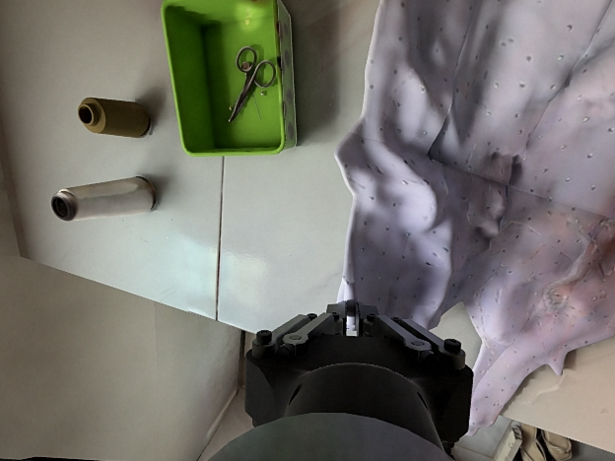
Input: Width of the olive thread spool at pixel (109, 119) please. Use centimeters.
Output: 4.0
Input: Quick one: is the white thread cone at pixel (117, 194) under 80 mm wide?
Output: Yes
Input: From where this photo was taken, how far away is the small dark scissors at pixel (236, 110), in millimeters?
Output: 343
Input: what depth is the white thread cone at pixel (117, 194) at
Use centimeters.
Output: 36.7
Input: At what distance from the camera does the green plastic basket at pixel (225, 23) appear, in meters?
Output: 0.324
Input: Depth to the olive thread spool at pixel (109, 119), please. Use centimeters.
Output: 33.5
